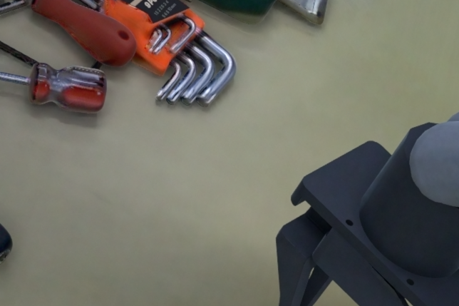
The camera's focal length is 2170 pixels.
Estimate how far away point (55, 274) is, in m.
1.234
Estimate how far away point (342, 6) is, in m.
1.451
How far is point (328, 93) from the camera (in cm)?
140.0
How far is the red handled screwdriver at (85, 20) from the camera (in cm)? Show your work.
Physical size ≈ 2.2 cm
Opposite edges: (74, 39), (93, 10)
Apparent size = √((93 − 74)² + (39 − 10)²) = 35 px
Depth = focal length × physical size / apparent size = 2170 × 2.2 / 35 = 136.4 cm
